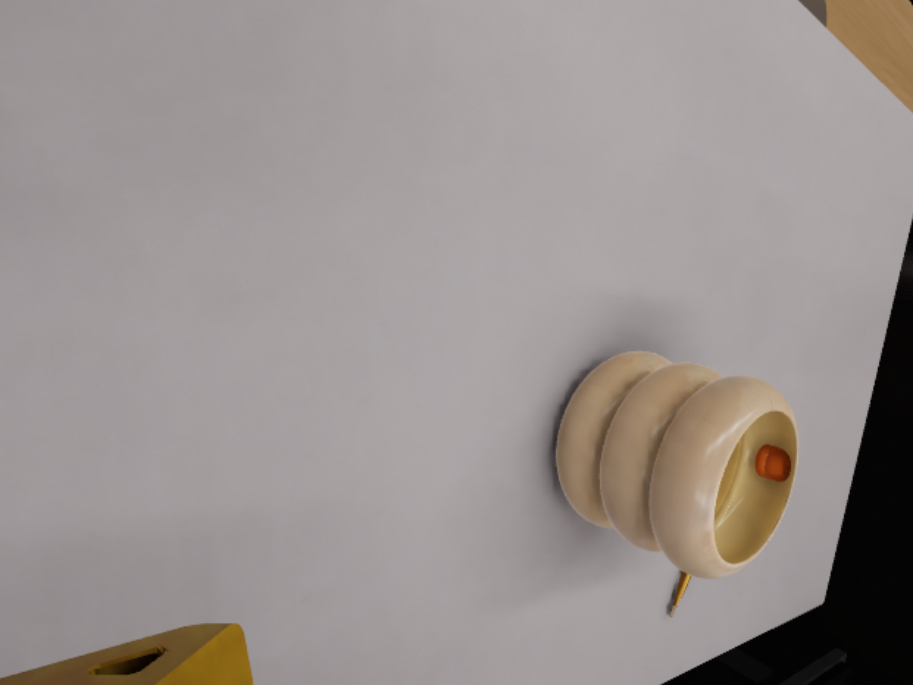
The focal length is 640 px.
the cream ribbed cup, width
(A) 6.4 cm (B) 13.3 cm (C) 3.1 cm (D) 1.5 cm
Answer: B
